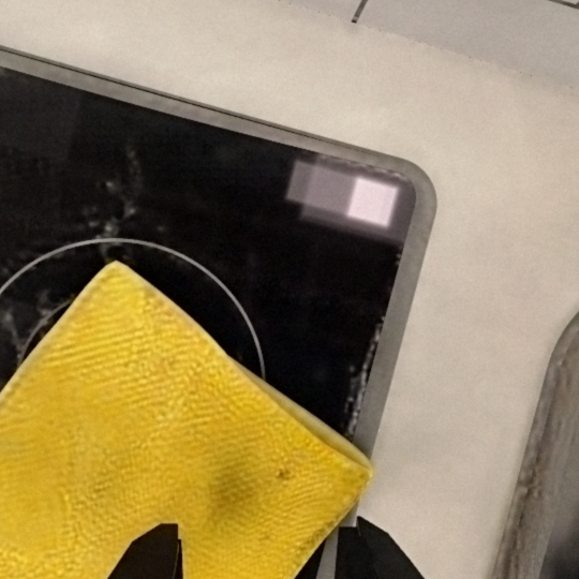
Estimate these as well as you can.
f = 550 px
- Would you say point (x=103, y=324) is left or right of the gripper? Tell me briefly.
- Left!
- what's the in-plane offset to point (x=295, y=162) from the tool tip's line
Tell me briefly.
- Shift 11mm to the right and 90mm up.
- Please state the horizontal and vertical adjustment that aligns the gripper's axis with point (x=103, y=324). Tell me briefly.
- Shift 44mm to the left and 47mm up.
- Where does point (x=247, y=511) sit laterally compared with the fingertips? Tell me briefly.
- Roughly 4mm to the left.
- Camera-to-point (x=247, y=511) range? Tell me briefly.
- About 160mm from the camera.
